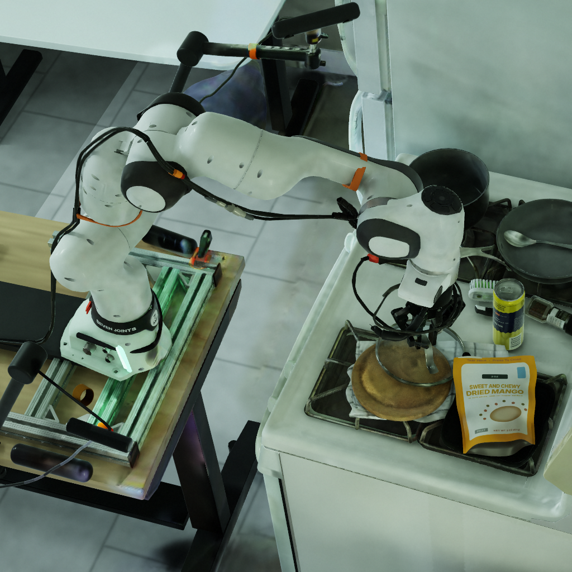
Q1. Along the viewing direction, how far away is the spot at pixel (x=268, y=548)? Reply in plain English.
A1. 3.62 metres from the camera.

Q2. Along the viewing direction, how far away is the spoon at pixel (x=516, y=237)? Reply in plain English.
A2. 2.92 metres from the camera.

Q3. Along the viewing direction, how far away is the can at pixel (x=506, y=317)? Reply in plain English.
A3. 2.72 metres from the camera.

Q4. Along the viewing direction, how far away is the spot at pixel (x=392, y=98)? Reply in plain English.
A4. 3.09 metres from the camera.

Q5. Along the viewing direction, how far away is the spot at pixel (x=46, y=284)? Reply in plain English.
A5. 3.25 metres from the camera.

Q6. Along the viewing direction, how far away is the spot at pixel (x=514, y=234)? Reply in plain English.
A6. 2.92 metres from the camera.

